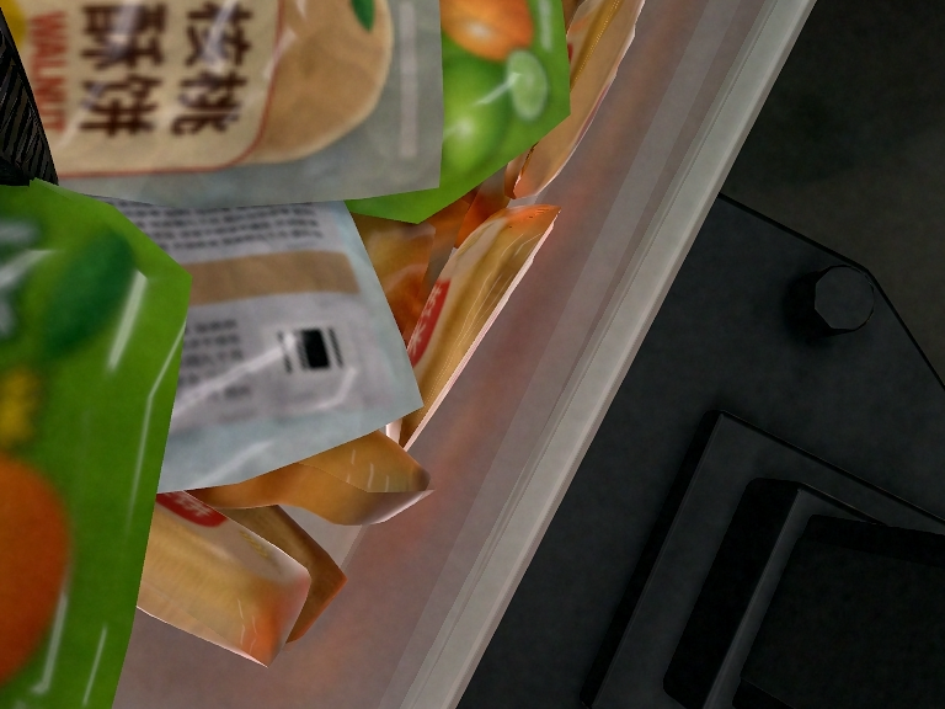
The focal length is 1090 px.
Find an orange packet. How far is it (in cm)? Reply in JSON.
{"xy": [459, 294], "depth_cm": 32.0}
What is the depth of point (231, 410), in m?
0.293
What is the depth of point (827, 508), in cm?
76.1
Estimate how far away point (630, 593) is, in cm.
83.2
